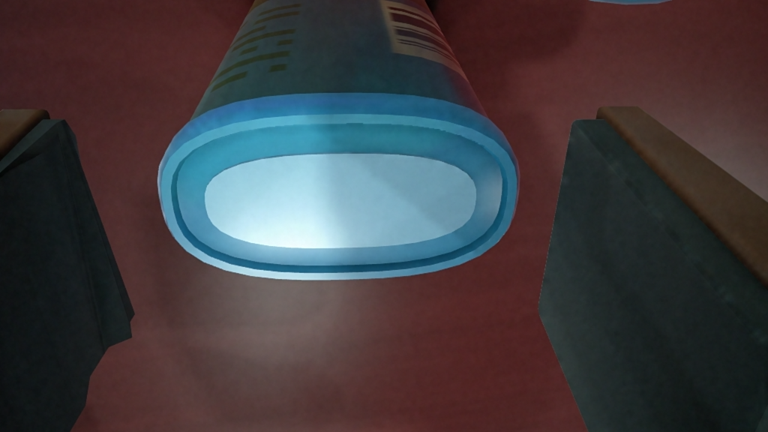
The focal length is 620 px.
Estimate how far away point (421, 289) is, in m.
0.174
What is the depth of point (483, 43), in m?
0.139
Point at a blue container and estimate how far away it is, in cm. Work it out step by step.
Position in the image: (389, 142)
Edges: (172, 139), (506, 139)
Size in pixels = 506 - 172 = 334 px
Actual size ~ 3.5 cm
Depth = focal length * actual size / size in pixels = 620 * 3.5 / 334 = 6.5 cm
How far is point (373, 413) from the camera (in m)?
0.198
